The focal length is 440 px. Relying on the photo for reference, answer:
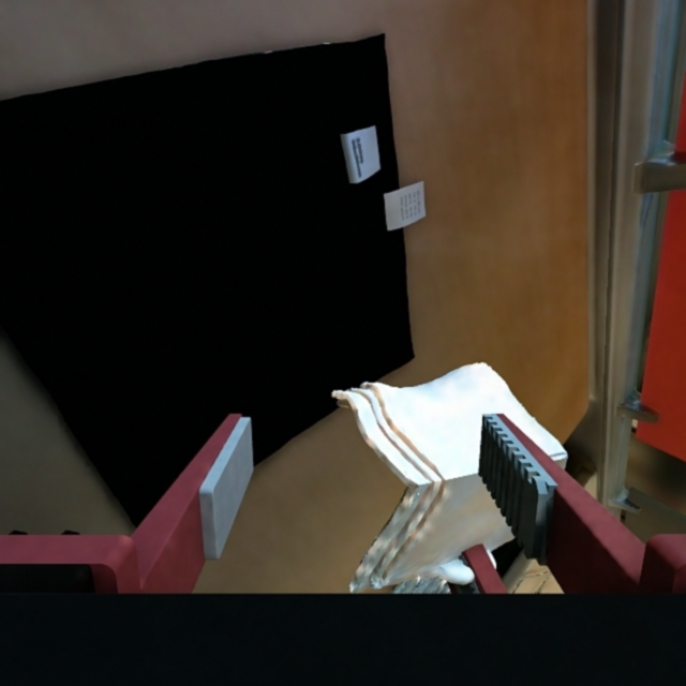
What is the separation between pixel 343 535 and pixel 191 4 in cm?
54.5

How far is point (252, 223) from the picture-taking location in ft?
1.066

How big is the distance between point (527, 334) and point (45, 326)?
0.638 metres

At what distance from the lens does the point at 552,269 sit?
0.673 m

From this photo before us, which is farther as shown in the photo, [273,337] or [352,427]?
[352,427]

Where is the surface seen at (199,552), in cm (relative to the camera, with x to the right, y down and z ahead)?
(-3.1, 4.5, 9.6)

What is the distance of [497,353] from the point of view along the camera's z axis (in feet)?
2.152

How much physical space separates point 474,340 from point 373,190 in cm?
28.9

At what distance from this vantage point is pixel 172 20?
25.5cm

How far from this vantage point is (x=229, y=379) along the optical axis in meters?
0.364

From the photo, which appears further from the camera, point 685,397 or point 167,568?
point 685,397

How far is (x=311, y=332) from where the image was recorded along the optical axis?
402 millimetres

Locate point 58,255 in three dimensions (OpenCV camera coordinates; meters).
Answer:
(-0.165, -0.051, 0.257)

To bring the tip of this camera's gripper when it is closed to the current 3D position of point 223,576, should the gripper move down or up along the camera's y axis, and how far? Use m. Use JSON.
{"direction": "down", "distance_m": 0.205}

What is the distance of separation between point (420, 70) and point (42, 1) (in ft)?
0.909

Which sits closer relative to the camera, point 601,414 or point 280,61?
point 280,61

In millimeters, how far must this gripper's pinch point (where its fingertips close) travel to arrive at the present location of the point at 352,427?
365

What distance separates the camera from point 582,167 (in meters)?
0.620

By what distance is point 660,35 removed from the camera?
1.691ft

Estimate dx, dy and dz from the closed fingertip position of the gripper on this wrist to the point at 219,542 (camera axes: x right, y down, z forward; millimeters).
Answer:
(-35, 14, -37)

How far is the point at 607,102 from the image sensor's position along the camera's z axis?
58.1cm

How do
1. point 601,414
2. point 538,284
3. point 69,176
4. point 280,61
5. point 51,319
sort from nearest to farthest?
point 69,176 < point 51,319 < point 280,61 < point 538,284 < point 601,414

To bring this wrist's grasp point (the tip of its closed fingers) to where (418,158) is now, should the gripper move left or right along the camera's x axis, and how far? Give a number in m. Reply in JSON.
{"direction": "right", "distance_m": 0.064}

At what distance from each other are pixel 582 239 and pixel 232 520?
746 millimetres

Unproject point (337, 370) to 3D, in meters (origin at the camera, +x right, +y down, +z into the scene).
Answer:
(-0.006, 0.027, 0.442)

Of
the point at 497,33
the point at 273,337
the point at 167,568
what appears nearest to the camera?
the point at 167,568

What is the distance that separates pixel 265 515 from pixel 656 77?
2.270 ft
